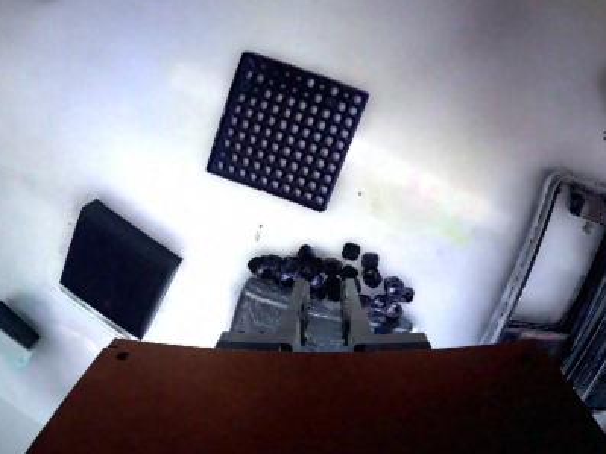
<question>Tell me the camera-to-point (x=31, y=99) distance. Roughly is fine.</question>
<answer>23cm</answer>
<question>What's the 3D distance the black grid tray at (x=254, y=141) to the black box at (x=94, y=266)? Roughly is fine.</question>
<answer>15cm</answer>
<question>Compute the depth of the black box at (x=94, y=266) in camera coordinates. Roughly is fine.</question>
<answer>24cm</answer>
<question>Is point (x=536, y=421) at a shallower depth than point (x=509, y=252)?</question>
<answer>yes</answer>
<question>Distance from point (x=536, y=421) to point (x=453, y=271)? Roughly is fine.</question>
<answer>18cm</answer>
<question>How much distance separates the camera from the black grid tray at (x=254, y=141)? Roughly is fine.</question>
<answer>23cm</answer>
